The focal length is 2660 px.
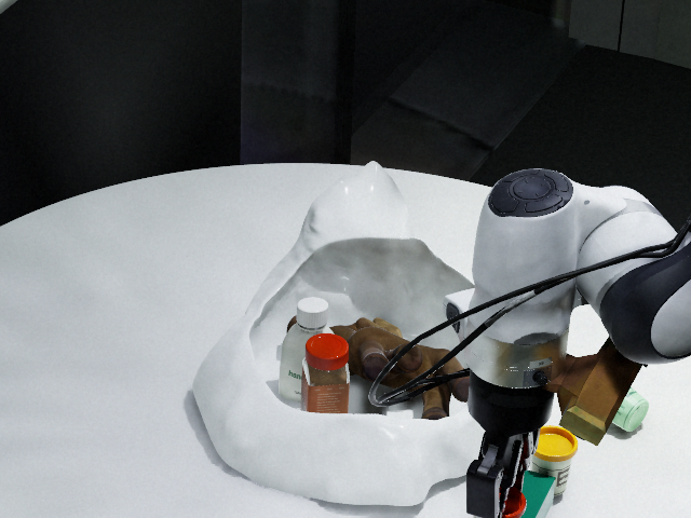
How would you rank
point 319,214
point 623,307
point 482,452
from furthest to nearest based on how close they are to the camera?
point 319,214 > point 482,452 > point 623,307

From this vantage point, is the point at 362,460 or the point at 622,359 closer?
the point at 622,359

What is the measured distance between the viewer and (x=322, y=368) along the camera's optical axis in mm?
2644

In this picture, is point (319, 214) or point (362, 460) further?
point (319, 214)

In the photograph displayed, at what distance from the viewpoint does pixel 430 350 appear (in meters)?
2.741

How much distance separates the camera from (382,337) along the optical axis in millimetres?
2738

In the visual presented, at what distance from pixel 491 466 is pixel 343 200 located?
57.7 centimetres

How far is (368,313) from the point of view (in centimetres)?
283.2

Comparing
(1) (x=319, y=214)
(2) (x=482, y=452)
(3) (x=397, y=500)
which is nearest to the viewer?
(2) (x=482, y=452)

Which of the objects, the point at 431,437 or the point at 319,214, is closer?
the point at 431,437

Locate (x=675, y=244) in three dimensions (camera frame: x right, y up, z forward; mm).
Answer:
(270, 12, 2185)

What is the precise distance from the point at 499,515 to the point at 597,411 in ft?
0.548

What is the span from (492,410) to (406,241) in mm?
503

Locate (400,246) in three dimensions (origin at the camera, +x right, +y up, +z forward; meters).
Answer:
(0.057, 0.013, 2.790)

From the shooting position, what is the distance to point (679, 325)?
2185 millimetres

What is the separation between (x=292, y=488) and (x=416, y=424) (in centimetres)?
13.9

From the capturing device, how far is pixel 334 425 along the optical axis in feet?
8.594

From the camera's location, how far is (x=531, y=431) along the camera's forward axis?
231.8 centimetres

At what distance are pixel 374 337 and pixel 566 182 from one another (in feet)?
1.820

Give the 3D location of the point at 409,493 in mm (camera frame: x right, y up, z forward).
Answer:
(63, -229, 2598)

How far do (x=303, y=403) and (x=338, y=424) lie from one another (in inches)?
3.21

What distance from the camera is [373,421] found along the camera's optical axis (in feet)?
8.566

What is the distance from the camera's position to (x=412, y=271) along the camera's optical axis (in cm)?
281.7
